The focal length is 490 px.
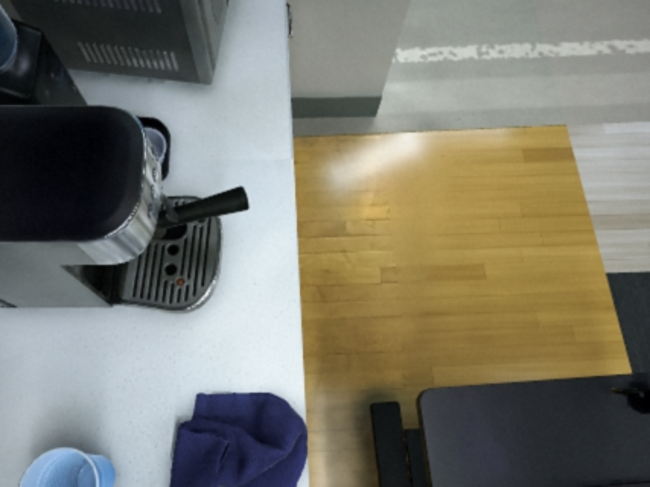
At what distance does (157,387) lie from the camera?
706mm

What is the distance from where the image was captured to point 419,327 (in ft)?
5.39

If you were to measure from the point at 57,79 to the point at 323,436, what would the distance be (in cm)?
123.4

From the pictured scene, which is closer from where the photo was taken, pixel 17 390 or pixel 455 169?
pixel 17 390

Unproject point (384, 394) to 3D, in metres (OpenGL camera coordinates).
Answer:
(0.188, -0.482, -1.561)

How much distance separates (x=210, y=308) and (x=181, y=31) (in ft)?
1.43

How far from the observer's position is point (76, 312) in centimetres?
73.2

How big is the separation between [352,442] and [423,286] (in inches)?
22.11

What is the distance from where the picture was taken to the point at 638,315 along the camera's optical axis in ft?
5.65

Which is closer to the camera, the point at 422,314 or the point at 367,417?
the point at 367,417

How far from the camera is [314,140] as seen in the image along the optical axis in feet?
6.08

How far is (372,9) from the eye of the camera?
55.45 inches

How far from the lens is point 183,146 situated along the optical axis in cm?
84.3

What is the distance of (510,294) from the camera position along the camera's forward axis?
67.34 inches

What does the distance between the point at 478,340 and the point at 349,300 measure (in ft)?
1.47

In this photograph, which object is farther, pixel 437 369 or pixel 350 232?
pixel 350 232

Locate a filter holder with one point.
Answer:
(212, 204)

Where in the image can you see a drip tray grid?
[163,279]

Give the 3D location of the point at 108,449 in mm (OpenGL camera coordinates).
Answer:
(-306, -292, -673)
